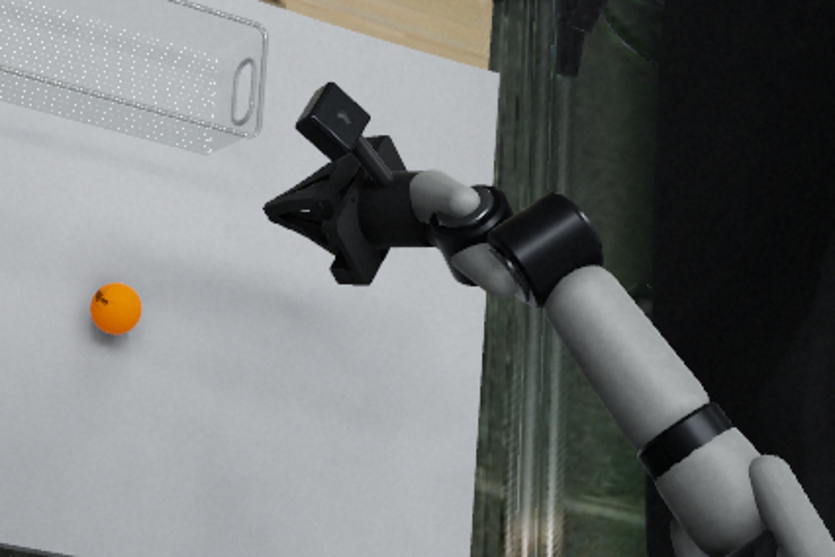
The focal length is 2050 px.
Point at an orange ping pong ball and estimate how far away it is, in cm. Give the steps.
Location: (110, 304)
Edge pixels: (115, 282), (115, 334)
Size in the image = 334 - 282 = 52 px
Physical size ~ 4.0 cm
Distance = focal length * physical size / size in the image = 2050 * 4.0 / 52 = 157.7 cm
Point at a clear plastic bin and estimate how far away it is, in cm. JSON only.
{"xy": [134, 77], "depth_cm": 167.8}
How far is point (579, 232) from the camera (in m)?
1.38
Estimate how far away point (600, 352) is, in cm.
137.0
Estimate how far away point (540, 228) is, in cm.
138.6
